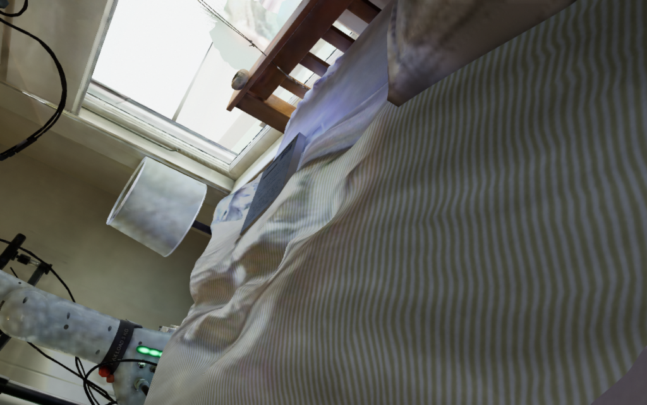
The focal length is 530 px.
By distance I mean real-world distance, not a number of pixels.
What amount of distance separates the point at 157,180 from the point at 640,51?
4.925 feet

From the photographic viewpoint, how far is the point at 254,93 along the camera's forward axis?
1.308 meters

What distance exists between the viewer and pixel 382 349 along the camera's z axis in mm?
453

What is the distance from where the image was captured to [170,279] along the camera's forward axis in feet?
7.114

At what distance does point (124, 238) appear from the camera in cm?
212.9

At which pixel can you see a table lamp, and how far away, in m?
(148, 198), 1.645 m

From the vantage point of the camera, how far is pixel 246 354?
64.7 centimetres

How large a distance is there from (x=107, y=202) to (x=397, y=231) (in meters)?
1.899

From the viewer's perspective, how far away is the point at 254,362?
2.025ft

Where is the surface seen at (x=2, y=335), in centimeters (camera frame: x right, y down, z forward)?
(-90.9, 37.5, 150.4)

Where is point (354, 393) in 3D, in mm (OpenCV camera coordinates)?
(27, 166, 461)

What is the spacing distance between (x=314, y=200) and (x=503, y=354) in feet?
1.319

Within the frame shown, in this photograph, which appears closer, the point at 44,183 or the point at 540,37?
the point at 540,37

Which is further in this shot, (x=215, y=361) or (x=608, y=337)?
(x=215, y=361)

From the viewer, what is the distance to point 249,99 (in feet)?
4.320

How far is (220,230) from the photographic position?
1.098 m

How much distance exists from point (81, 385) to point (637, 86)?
6.514ft
